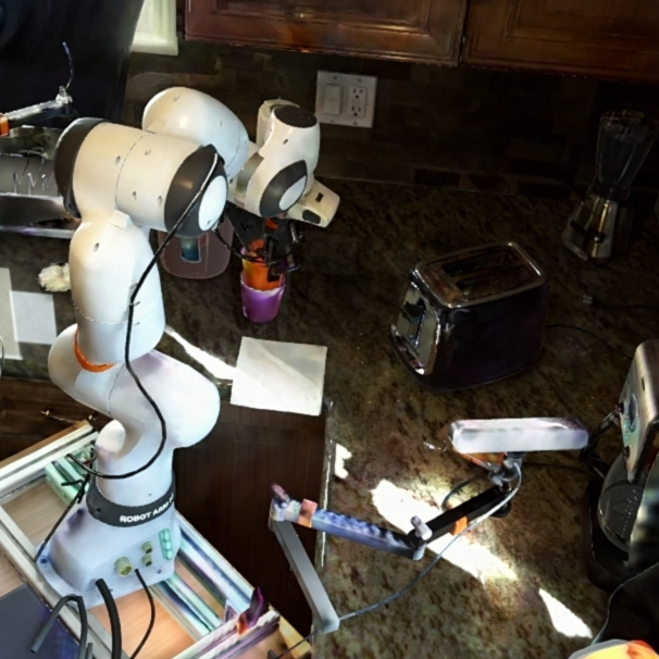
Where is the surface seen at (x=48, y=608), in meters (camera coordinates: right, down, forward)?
(-0.408, 0.404, 1.769)

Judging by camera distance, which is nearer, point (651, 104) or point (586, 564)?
point (586, 564)

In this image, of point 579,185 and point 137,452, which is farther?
point 579,185

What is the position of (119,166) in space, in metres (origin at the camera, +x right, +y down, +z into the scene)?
(-0.247, -0.191, 1.435)

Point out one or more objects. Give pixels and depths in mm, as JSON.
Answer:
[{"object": "toaster", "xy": [457, 340], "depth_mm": 2015}, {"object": "white paper napkin", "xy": [263, 369], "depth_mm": 2100}, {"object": "blender jug", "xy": [619, 152], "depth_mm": 2244}]

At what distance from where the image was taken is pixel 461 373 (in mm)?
2065

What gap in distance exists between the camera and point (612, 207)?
7.636ft

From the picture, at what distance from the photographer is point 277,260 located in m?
1.903

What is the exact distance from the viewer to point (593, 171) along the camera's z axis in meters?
2.504

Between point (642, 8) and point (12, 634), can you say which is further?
point (642, 8)

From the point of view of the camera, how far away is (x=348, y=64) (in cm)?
236.5

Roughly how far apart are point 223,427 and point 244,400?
0.139 m

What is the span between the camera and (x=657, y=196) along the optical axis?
2.538 m

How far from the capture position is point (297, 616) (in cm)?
251.9

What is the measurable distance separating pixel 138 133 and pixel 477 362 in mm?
821

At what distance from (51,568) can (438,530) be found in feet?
2.125

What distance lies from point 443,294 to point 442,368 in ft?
0.422

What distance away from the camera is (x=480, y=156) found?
249.1 centimetres
